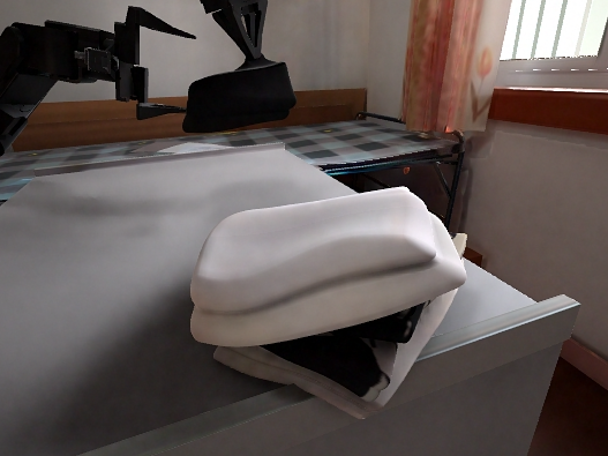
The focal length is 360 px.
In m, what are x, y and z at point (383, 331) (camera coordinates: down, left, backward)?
(0.059, -0.045, -0.206)

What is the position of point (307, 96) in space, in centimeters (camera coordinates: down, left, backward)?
(-74.6, -1.9, -204.2)

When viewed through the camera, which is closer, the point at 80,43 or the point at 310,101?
the point at 80,43

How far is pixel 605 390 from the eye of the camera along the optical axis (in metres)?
1.10

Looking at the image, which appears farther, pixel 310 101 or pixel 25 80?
pixel 310 101

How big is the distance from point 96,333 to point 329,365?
8.43 inches

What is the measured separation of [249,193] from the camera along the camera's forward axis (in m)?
0.64

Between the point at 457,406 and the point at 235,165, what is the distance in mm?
680

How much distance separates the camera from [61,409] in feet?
0.77

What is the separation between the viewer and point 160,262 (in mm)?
414

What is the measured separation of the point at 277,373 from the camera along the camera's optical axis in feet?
0.77

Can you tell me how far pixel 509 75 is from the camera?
4.367 feet

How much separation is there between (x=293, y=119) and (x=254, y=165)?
1304mm

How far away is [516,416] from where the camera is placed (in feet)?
1.08

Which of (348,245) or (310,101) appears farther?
(310,101)

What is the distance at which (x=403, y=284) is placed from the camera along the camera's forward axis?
0.19 meters

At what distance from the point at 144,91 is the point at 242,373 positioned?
18.78 inches

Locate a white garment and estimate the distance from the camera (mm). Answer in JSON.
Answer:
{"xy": [387, 230], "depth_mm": 210}

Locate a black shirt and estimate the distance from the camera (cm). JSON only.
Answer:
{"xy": [219, 102], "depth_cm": 47.5}
